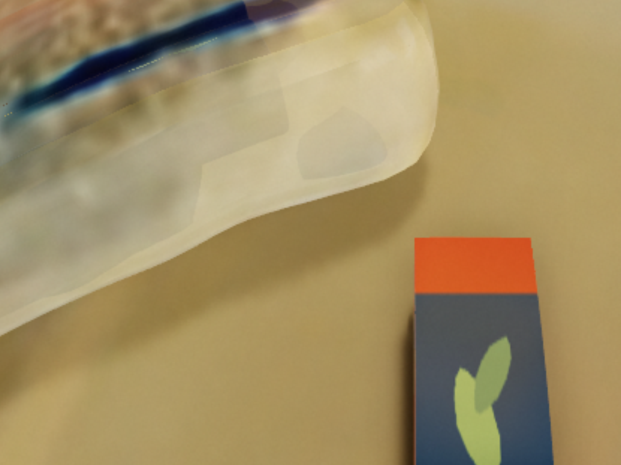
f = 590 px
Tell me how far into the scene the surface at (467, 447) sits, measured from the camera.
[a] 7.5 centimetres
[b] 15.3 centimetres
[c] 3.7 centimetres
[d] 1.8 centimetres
a
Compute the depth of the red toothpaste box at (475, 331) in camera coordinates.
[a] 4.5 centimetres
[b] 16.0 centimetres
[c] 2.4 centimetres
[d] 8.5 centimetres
d
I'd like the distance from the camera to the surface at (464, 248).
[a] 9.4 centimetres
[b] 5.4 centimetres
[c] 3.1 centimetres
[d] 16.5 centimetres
a
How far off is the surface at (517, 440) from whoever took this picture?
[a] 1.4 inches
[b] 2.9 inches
b
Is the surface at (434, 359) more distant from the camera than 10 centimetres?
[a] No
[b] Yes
a
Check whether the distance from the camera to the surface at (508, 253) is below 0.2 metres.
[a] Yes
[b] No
a
